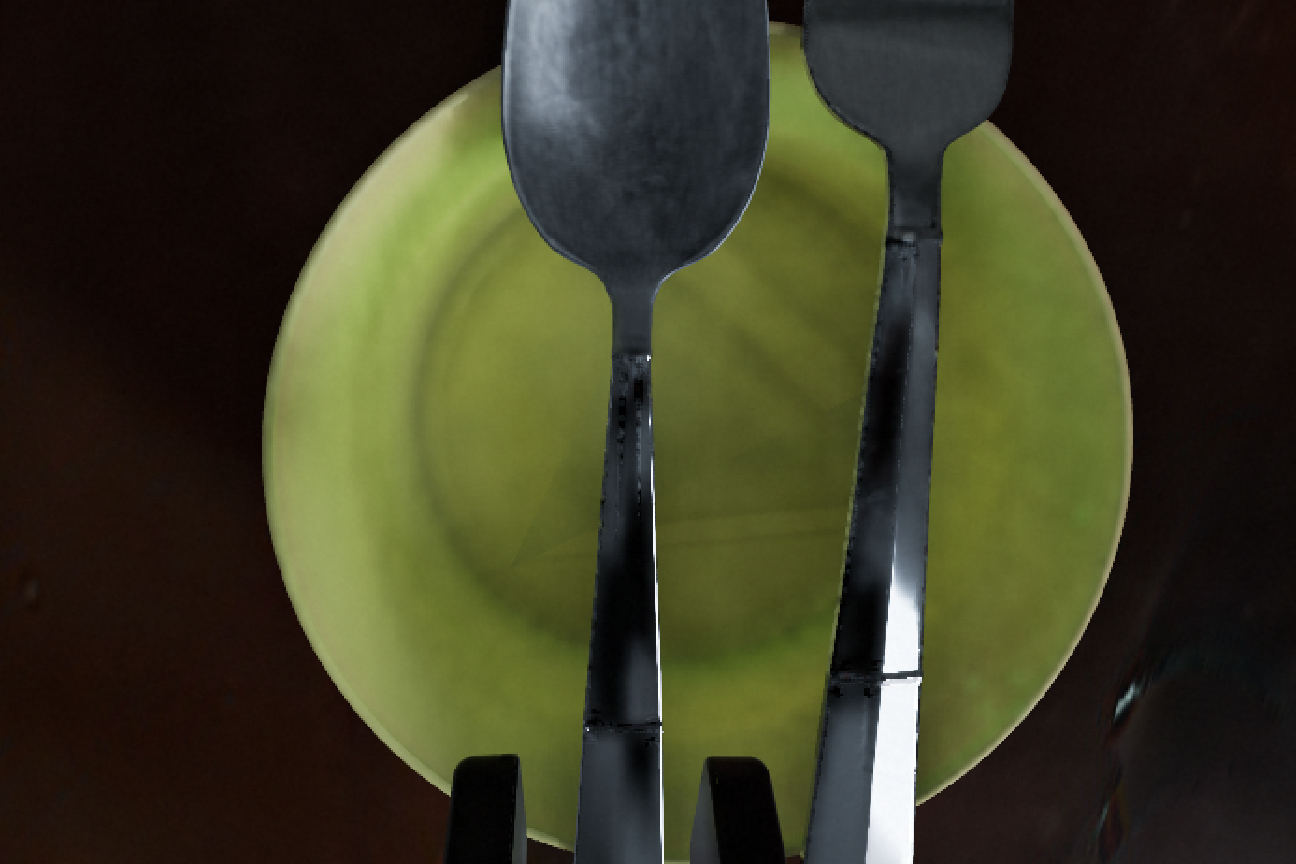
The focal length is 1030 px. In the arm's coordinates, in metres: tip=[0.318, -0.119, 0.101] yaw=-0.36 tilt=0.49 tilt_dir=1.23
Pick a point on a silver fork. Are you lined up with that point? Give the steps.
Silver fork: at (906, 28)
Spot straight below the gripper: (604, 706)
Offset right in the image ≈ 0.038 m
Offset up in the image ≈ 0.089 m
Image right, in the arm's axes = (cos(yaw), sin(yaw)) = (cos(-0.36), sin(-0.36)) = (0.936, -0.352)
Image up, in the arm's axes = (-sin(yaw), cos(yaw)) = (0.352, 0.936)
Move = offset right × image right + offset up × image up = 0.038 × (0.936, -0.352) + 0.089 × (0.352, 0.936) = (0.067, 0.070) m
Target = tip + move = (0.318, -0.119) + (0.067, 0.070) = (0.385, -0.049) m
Length of the move = √(0.067² + 0.070²) = 0.097 m
Lined up (within 0.02 m)? 0.097 ≥ 0.02, so no
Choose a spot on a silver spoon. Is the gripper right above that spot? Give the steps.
Silver spoon: at (629, 27)
Spot straight below the gripper: (604, 706)
Offset right in the image ≈ 0.003 m
Offset up in the image ≈ 0.090 m
Image right, in the arm's axes = (cos(yaw), sin(yaw)) = (cos(-0.36), sin(-0.36)) = (0.936, -0.352)
Image up, in the arm's axes = (-sin(yaw), cos(yaw)) = (0.352, 0.936)
Move = offset right × image right + offset up × image up = 0.003 × (0.936, -0.352) + 0.090 × (0.352, 0.936) = (0.034, 0.083) m
Target = tip + move = (0.318, -0.119) + (0.034, 0.083) = (0.352, -0.036) m
Length of the move = √(0.034² + 0.083²) = 0.090 m
Lined up (within 0.02 m)? 0.090 ≥ 0.02, so no
